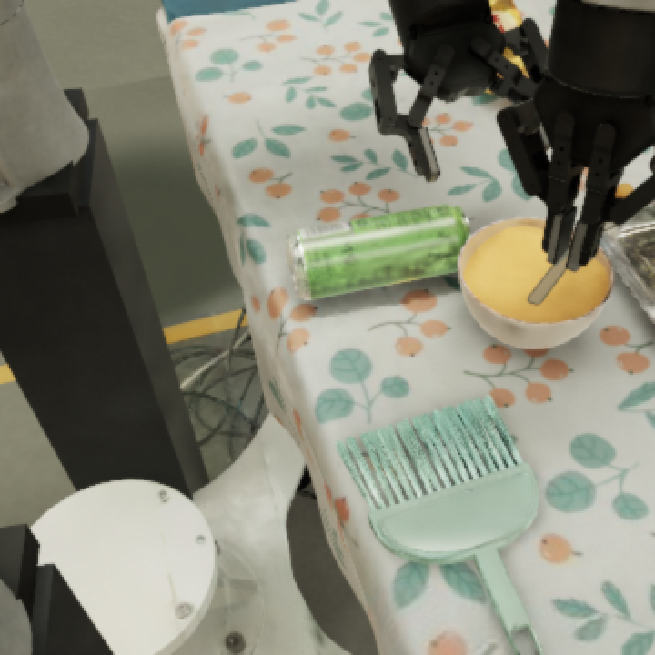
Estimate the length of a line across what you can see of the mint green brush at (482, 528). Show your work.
True size ≈ 9.2 cm
Endpoints: (411, 560), (538, 504)
Size in the image = sqrt((538 - 411)^2 + (560 - 504)^2) = 139 px
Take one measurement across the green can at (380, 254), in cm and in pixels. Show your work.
True size ≈ 5.6 cm
Endpoints: (374, 216), (386, 285)
Size in the image = sqrt((386 - 374)^2 + (285 - 216)^2) = 70 px
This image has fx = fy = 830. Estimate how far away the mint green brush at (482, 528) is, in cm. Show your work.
Distance from the camera = focal length * true size / size in the image = 830 * 9.2 / 139 = 54.9 cm
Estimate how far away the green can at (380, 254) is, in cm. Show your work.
Distance from the camera = focal length * true size / size in the image = 830 * 5.6 / 70 = 66.4 cm
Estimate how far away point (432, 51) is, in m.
0.64
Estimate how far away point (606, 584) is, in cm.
52.0
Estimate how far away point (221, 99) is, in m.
0.88
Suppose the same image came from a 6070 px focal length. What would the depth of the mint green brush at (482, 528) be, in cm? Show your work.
Distance from the camera = focal length * true size / size in the image = 6070 * 9.2 / 139 = 401.8 cm
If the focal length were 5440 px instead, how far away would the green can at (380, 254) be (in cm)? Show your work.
Distance from the camera = focal length * true size / size in the image = 5440 * 5.6 / 70 = 435.2 cm
